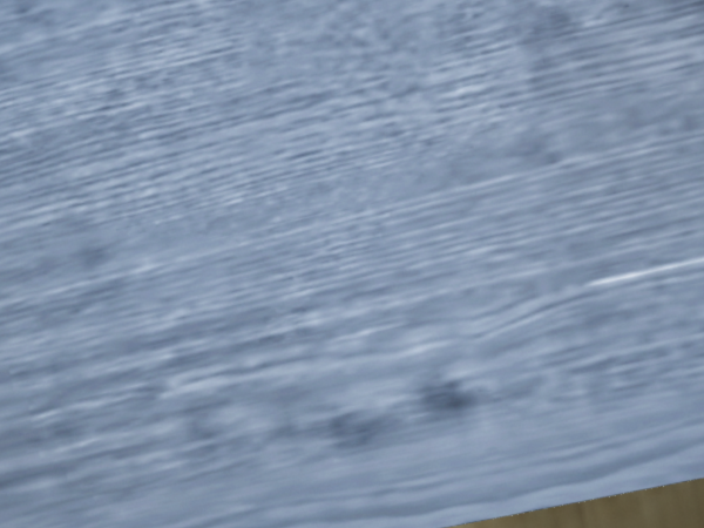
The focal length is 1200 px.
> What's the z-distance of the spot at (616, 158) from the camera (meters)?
Roughly 0.492 m.
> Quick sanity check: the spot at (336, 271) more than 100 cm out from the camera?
No.
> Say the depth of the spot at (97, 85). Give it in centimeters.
Roughly 51.5 cm.
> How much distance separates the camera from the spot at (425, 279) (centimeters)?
Roughly 49.8 cm.
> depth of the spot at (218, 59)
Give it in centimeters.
Roughly 51.0 cm.
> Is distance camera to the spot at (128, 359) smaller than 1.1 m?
Yes.
